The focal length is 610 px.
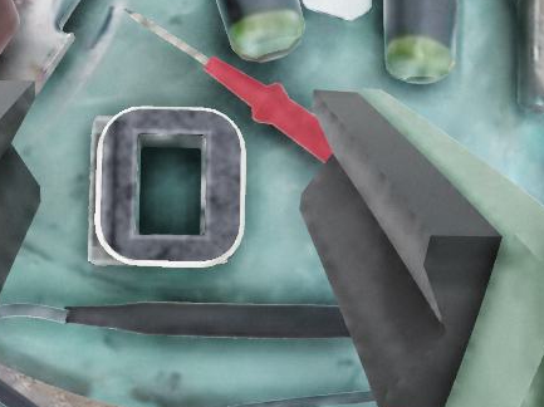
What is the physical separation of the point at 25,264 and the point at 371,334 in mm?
93

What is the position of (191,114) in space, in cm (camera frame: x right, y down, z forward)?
(-1.6, -1.8, 12.3)

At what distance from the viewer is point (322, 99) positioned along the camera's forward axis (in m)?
0.090

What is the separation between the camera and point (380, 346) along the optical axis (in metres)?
0.065

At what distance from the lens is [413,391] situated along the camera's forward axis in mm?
60

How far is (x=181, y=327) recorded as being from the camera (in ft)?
0.420

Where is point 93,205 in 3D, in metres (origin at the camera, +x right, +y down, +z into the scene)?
(-0.040, 0.000, 0.133)

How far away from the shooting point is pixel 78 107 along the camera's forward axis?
0.136m

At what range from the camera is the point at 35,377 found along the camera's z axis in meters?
0.136

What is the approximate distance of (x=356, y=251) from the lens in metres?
0.079

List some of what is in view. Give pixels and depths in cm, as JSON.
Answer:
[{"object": "red probe", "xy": [277, 111], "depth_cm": 13.4}]

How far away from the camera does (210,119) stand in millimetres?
124
